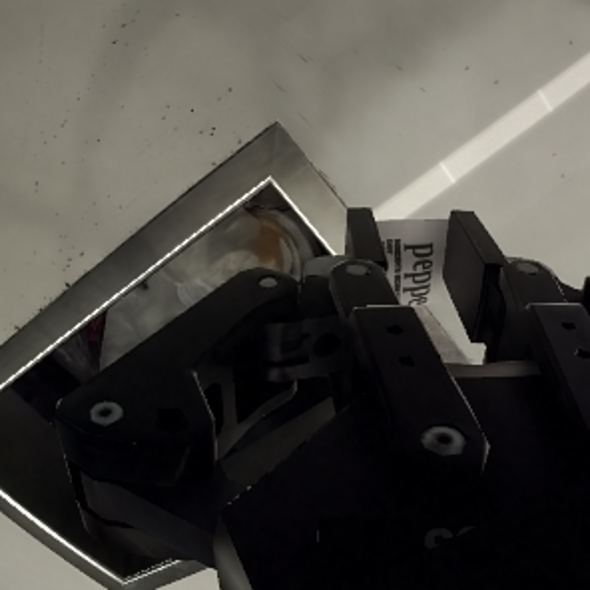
Input: closer one? the spot at pixel x=303, y=425 / the spot at pixel x=377, y=118
Output: The spot at pixel x=377, y=118, by the look of it.
Input: I'd like the distance from the camera to the spot at pixel x=292, y=433. Answer in cm.
Output: The spot at pixel x=292, y=433 sits about 38.8cm away.
Input: From where the camera is, is the spot at pixel x=505, y=491 the more distant one compared to the spot at pixel x=14, y=120?
Output: No
Input: Distance, the spot at pixel x=14, y=120 to the spot at pixel x=292, y=433? Answer in cm.
Output: I get 25.1cm.
Input: Range to the spot at pixel x=212, y=98? Answer in cm.
Output: I'd estimate 22.6cm.
Input: distance from camera to the spot at pixel x=276, y=158? Answer in cm.
Output: I'd say 23.6cm.
